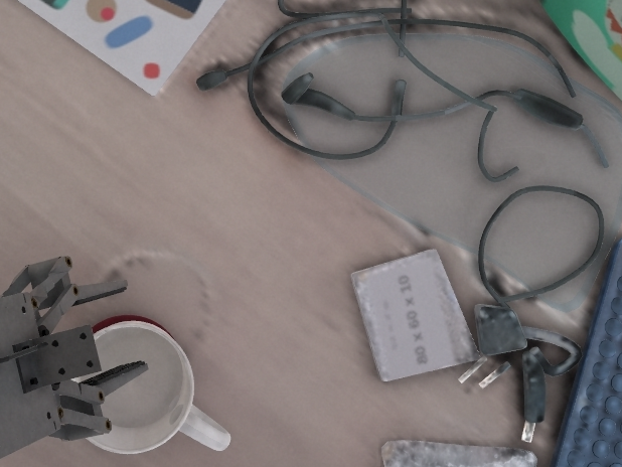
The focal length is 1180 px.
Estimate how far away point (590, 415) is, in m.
0.923
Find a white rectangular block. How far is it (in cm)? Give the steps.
Position in the image: (429, 318)
Edges: (398, 258), (430, 371)
Size in pixels = √((430 - 398)² + (371 - 258)²) = 117 px
Real size ≈ 9.0 cm
Depth = focal length × real size / size in pixels = 1180 × 9.0 / 117 = 90.8 cm
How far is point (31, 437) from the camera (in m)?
0.642
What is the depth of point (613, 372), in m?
0.930
